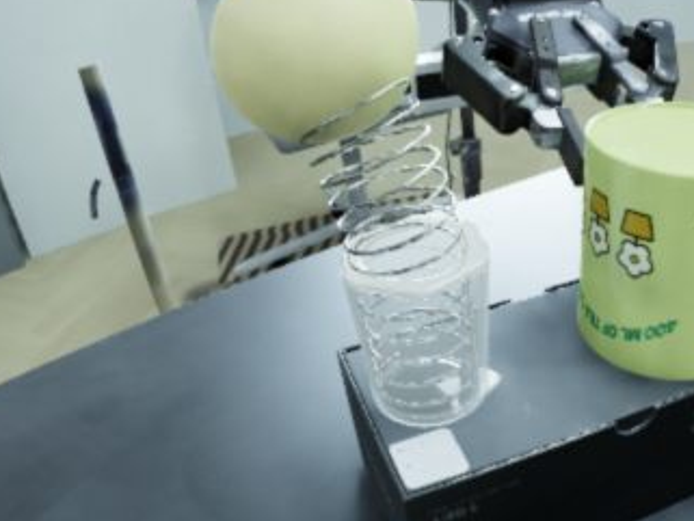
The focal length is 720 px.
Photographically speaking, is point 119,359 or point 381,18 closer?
point 381,18

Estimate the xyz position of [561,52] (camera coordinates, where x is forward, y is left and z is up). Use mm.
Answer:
(363, -111, 114)

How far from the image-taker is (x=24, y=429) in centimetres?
44.5

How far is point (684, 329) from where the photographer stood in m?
0.261

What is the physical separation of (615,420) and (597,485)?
0.113 feet

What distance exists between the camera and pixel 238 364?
18.29 inches

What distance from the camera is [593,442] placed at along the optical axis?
0.862ft

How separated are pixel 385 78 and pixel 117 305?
1.948m

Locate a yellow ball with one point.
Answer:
(277,24)

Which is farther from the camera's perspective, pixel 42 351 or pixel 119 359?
pixel 42 351

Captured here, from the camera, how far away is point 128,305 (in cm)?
203.0

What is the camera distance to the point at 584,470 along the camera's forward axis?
270 mm

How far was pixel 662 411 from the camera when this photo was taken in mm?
266

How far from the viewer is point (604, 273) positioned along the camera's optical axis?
27.7 cm

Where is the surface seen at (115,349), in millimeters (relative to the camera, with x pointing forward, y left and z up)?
(507, 171, -61)

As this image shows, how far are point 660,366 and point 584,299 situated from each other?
0.045 metres

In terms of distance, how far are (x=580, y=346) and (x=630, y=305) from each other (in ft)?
0.138

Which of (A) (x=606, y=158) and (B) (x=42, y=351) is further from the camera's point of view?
(B) (x=42, y=351)
